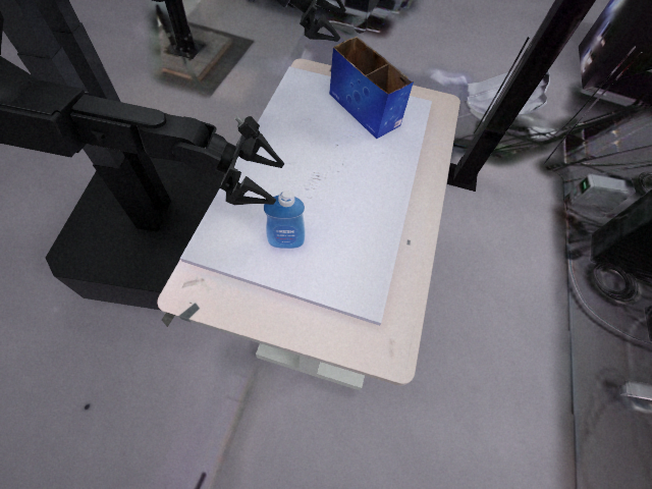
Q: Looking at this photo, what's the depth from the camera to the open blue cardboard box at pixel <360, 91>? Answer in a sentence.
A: From the viewpoint of this photo, the open blue cardboard box at pixel <360, 91> is 107.4 cm away.
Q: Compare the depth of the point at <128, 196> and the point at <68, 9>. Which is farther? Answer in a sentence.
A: Depth comparison of the point at <128, 196> and the point at <68, 9>: the farther is the point at <128, 196>.
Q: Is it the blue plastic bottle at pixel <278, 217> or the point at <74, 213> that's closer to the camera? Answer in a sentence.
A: Of the blue plastic bottle at pixel <278, 217> and the point at <74, 213>, the lower depth value goes to the blue plastic bottle at pixel <278, 217>.
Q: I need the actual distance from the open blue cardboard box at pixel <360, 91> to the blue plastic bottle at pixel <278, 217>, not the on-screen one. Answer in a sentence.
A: Taking depth into account, the open blue cardboard box at pixel <360, 91> and the blue plastic bottle at pixel <278, 217> are 51.5 cm apart.
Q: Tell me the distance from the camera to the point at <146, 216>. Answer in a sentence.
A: Seen from the camera, the point at <146, 216> lies at a depth of 130.3 cm.
